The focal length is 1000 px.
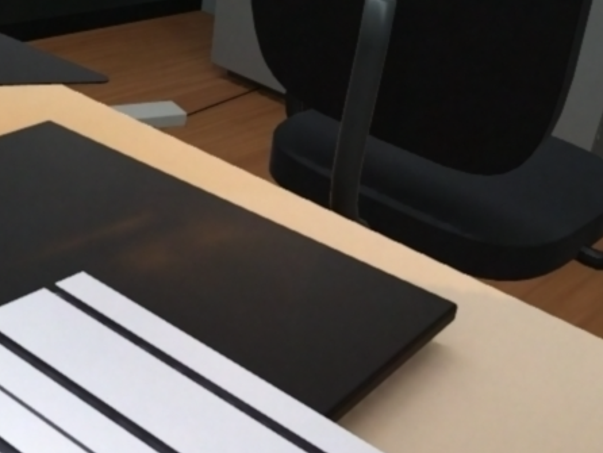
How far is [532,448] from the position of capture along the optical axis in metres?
0.526

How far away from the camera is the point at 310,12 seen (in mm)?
1304

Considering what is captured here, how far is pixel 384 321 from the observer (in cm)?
56.2

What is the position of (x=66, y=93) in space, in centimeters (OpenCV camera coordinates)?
(-19.8, -11.1, 86.8)

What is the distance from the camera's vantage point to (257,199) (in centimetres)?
74.4

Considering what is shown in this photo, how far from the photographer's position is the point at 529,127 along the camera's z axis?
3.815 feet

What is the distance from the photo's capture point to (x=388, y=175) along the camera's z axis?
4.661ft

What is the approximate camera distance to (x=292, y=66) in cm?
136.3

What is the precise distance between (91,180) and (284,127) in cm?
86.8

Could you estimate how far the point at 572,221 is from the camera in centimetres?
137.4

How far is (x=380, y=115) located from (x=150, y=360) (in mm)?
934

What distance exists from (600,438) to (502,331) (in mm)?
107

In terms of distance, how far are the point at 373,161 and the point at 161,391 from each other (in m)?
1.095

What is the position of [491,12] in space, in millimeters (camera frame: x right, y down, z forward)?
(211, -235, 1134)

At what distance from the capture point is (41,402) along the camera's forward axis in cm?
36.8

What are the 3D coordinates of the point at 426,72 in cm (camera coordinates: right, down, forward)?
(15.1, -18.4, 122.5)
